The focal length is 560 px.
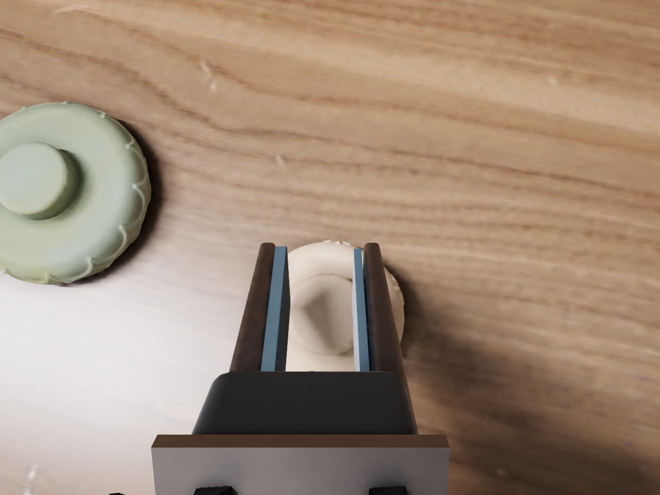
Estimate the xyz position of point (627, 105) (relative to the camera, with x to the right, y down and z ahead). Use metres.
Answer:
(0.110, -0.053, 0.209)

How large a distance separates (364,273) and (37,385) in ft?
0.423

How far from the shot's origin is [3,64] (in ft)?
0.720

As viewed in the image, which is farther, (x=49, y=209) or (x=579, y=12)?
(x=579, y=12)

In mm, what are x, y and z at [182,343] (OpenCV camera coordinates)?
(-52, 33, 197)

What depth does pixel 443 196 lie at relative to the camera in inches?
8.04

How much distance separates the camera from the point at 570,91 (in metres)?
0.210

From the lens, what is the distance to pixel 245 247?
203mm

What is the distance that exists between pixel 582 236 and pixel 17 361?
0.670 feet

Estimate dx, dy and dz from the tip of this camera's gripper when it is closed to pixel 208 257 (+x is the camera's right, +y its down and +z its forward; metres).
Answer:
(-0.041, -0.004, 0.048)

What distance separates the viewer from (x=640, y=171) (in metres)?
0.204

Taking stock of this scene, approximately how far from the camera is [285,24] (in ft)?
0.719

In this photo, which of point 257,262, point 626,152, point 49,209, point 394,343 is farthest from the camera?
point 626,152

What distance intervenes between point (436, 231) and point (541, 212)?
0.125 feet

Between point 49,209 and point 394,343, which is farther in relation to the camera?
point 49,209

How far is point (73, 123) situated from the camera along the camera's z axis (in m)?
0.195

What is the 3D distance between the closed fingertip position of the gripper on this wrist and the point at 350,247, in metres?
0.035

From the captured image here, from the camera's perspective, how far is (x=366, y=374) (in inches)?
2.65

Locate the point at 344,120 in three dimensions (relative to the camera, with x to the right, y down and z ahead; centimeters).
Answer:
(0.5, -4.7, 21.1)

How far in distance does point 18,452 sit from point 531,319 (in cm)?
18.2

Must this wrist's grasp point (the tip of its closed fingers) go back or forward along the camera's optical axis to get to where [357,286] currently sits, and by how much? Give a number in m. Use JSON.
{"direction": "back", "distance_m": 0.018}

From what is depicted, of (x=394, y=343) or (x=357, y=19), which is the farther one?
(x=357, y=19)

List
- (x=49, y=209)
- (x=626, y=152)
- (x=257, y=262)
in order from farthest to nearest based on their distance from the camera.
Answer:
(x=626, y=152) > (x=49, y=209) > (x=257, y=262)

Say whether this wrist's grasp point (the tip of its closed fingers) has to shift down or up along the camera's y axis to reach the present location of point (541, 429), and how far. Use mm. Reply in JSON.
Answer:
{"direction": "down", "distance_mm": 53}

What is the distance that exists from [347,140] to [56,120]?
0.335 ft

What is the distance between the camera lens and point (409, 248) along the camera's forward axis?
201 mm

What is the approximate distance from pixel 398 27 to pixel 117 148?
114 mm
